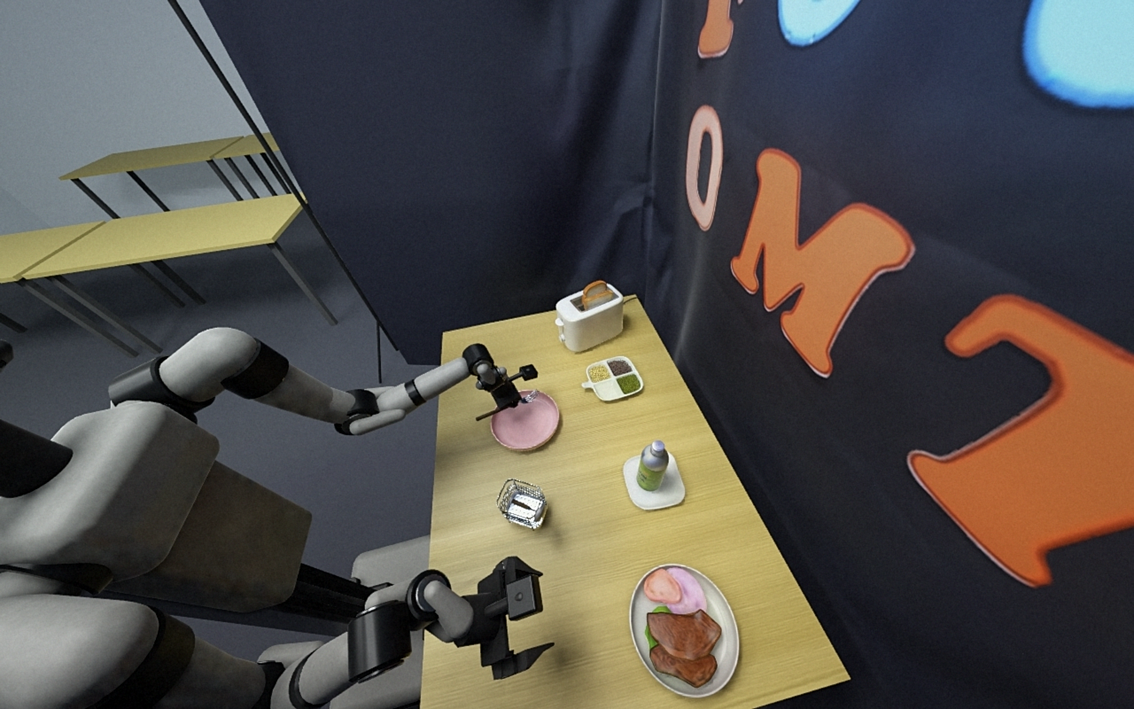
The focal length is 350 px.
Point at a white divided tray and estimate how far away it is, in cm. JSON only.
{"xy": [613, 392], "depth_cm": 109.3}
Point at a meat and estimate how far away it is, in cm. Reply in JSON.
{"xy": [709, 666], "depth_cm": 63.7}
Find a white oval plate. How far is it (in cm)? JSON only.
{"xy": [643, 605], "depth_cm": 71.9}
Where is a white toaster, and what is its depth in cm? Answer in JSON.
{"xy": [570, 318], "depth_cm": 111.1}
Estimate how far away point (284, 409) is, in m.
0.629
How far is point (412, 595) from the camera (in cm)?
43.3
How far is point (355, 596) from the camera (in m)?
1.015
